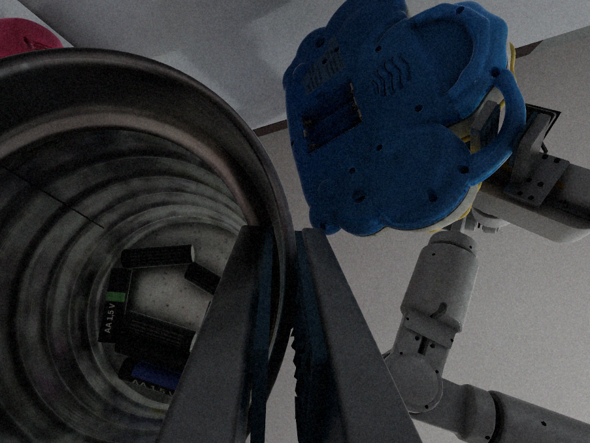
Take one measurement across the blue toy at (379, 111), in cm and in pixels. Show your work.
True span ≈ 18.3 cm
Opposite edges: (287, 123), (521, 93)
Span in pixels = √((521 - 287)² + (123 - 93)²) = 236 px
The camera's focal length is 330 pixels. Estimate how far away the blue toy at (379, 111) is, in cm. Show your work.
Distance = focal length · true span / span in pixels = 330 · 18.3 / 236 = 25.6 cm
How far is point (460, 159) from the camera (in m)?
0.226
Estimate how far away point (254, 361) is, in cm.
4.4
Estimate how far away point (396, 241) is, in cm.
142.7
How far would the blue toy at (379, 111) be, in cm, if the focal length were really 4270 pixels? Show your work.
Distance = focal length · true span / span in pixels = 4270 · 18.3 / 236 = 331.1 cm
